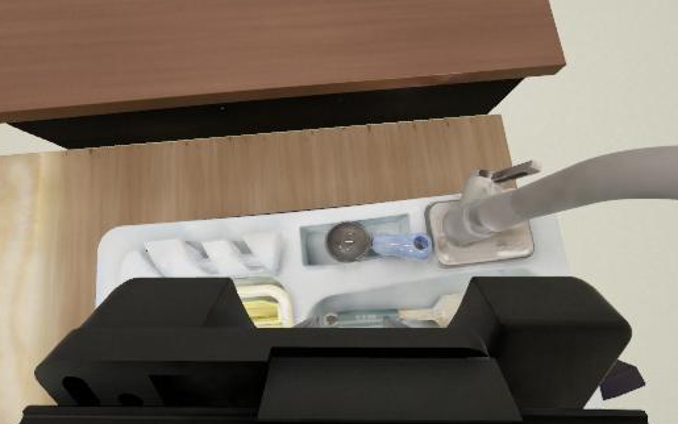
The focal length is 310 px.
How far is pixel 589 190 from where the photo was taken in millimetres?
116

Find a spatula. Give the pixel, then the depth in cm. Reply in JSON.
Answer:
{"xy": [443, 314], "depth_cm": 29.7}

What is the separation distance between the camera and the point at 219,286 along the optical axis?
0.051 metres

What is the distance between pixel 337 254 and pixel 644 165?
19.6cm

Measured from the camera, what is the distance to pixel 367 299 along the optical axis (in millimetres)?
305

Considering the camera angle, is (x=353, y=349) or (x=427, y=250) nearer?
(x=353, y=349)

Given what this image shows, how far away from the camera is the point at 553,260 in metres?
0.259

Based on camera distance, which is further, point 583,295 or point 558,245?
point 558,245

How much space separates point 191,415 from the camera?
0.131ft

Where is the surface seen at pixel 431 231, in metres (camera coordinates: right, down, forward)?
(0.077, 0.017, 0.253)

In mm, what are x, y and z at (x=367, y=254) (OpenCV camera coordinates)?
(28, 42, 292)

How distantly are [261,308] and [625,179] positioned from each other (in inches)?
10.24

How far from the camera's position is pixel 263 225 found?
0.256 m

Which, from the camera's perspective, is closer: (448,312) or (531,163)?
(531,163)

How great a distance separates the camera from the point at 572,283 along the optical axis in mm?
49

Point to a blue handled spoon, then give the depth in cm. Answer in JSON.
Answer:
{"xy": [348, 246], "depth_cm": 26.6}

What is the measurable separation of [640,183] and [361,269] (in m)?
0.181

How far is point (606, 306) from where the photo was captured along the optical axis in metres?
0.045
